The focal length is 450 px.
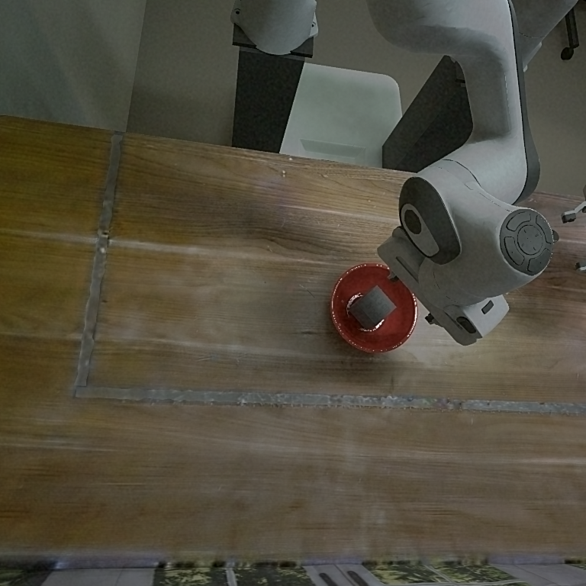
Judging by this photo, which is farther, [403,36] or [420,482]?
[420,482]

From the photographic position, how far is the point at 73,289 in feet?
2.564

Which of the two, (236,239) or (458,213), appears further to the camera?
(236,239)

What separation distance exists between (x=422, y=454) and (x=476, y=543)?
0.584 feet

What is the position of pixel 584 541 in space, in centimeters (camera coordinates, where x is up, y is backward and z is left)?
(-46.0, -84.0, -53.9)

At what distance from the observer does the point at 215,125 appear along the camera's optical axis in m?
1.839

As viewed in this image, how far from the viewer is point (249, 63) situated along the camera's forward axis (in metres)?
0.983

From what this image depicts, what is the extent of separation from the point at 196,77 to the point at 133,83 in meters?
0.251

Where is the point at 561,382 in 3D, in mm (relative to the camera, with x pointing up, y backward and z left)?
(-179, -904, -536)

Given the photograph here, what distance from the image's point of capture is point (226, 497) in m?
0.751

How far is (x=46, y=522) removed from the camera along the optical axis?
0.699m

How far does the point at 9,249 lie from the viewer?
778 millimetres

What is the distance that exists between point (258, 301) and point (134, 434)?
30.7 cm

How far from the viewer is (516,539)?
2.685ft

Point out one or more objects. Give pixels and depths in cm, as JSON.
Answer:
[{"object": "dark grey block", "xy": [375, 310], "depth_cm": 80.6}]

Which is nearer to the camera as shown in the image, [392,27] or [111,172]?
[392,27]

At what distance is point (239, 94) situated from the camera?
3.561ft

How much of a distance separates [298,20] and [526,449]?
0.944 meters
